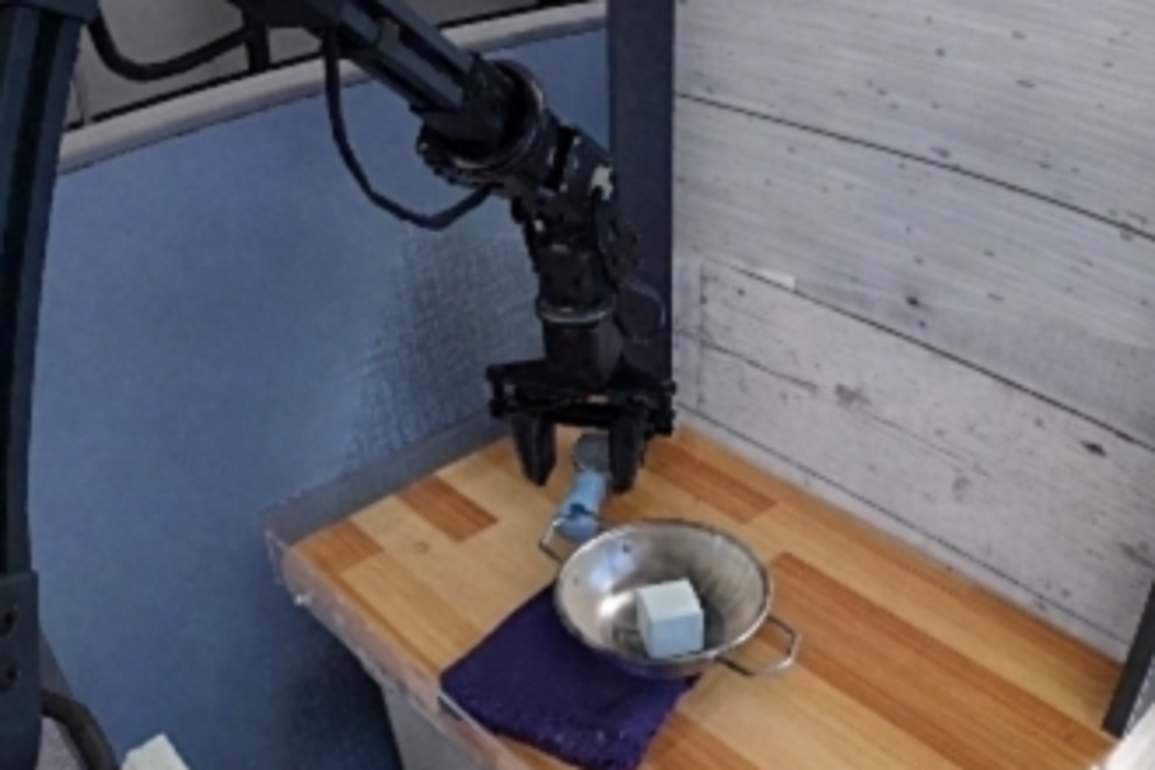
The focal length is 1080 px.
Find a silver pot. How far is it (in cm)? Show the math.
Location: (593, 607)
Opposite edges: (553, 589), (769, 607)
Span in pixels = sqrt((769 - 553)**2 + (607 - 589)**2) = 217 px
Actual span ~ 9.6 cm
Depth = focal length * actual span / span in pixels = 1080 * 9.6 / 217 = 47.8 cm
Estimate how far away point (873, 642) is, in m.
0.509
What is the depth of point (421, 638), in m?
0.507
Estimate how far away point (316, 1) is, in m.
0.269
